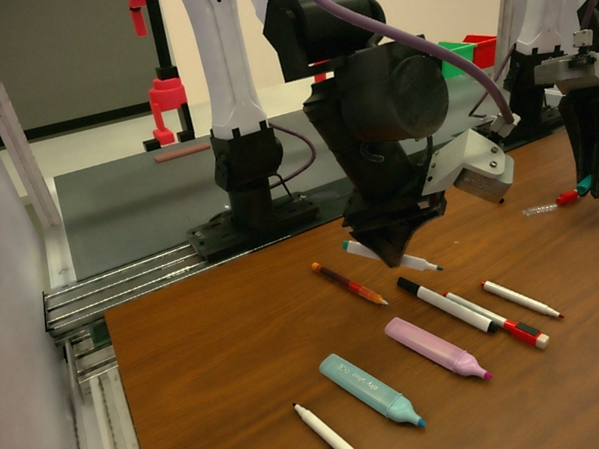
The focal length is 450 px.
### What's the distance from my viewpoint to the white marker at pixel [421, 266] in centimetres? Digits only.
48.5

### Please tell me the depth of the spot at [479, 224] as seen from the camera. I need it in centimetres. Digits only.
63.6

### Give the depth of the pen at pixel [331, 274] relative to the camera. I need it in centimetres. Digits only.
55.8

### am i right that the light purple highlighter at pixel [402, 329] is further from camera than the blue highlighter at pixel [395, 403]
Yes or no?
yes

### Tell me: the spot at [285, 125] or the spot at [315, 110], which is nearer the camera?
spot at [315, 110]

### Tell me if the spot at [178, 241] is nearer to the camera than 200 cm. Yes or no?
yes

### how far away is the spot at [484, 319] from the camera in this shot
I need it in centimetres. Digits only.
45.3

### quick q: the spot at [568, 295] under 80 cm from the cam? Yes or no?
yes

